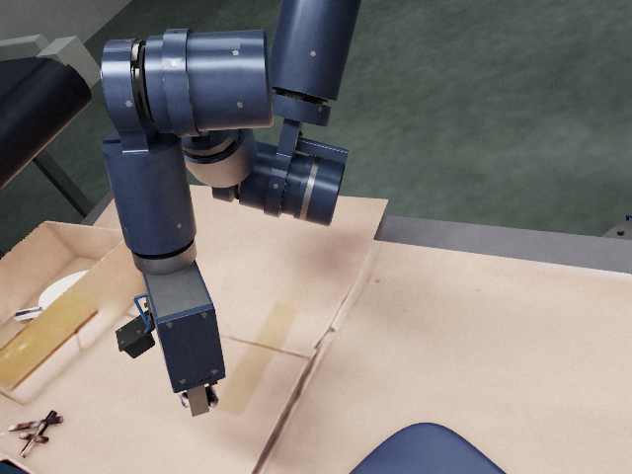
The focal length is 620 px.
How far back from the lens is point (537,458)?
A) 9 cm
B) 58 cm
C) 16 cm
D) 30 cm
B)
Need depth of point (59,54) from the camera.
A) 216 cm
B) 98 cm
B)
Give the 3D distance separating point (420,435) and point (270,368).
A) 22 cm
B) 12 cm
A)
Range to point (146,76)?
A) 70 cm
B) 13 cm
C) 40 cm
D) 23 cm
C)
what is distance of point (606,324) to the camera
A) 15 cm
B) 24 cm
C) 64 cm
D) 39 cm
C)
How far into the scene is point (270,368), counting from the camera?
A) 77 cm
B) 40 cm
A)
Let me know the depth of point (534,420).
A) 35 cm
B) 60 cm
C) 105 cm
B)
